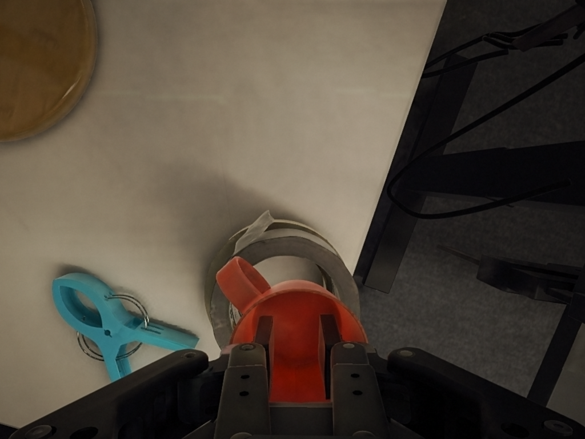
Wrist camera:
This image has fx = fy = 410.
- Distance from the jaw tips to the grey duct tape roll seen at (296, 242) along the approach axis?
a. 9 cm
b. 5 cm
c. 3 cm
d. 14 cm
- a
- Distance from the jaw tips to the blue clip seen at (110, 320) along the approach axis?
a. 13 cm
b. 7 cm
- a
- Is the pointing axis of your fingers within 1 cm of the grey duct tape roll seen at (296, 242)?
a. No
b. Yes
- a
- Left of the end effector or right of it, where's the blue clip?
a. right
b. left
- b
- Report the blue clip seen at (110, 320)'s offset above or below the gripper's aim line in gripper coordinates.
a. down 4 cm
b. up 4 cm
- a
